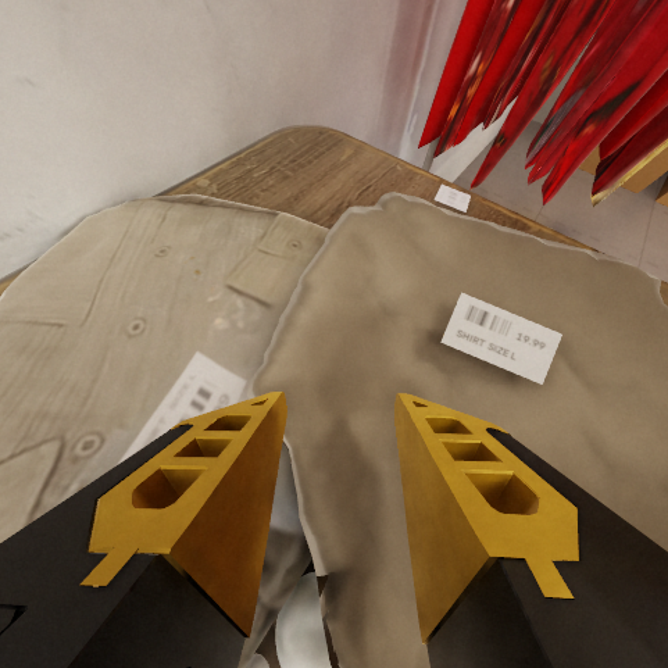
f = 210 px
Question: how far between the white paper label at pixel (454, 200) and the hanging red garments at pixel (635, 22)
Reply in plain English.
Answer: The actual distance between the white paper label at pixel (454, 200) and the hanging red garments at pixel (635, 22) is close to 27.9 centimetres.

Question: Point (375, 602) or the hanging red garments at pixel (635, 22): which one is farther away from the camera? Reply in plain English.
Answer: Between point (375, 602) and the hanging red garments at pixel (635, 22), the greater distance from the camera belongs to the hanging red garments at pixel (635, 22).

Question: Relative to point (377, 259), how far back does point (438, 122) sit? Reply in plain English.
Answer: Relative to point (377, 259), point (438, 122) is further back by 19.6 centimetres.

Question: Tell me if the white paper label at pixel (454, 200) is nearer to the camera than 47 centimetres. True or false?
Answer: true

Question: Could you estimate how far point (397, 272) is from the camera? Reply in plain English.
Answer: The distance between the lens and point (397, 272) is 17.3 centimetres.

